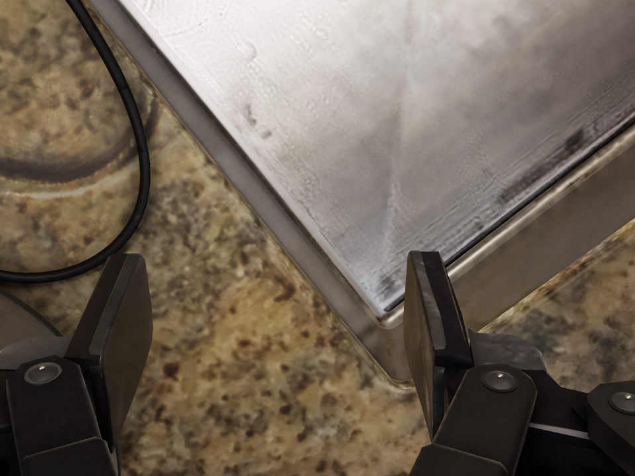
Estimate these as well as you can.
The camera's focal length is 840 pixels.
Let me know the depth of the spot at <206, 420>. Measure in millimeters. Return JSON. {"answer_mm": 509}
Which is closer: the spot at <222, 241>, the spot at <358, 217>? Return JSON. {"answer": "spot at <222, 241>"}
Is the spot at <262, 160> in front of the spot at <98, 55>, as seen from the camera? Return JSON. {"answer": false}
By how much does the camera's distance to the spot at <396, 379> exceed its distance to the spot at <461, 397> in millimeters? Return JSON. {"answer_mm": 411}
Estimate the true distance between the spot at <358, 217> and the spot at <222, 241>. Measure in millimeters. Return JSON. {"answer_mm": 174}
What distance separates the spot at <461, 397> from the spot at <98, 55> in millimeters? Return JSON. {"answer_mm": 392}
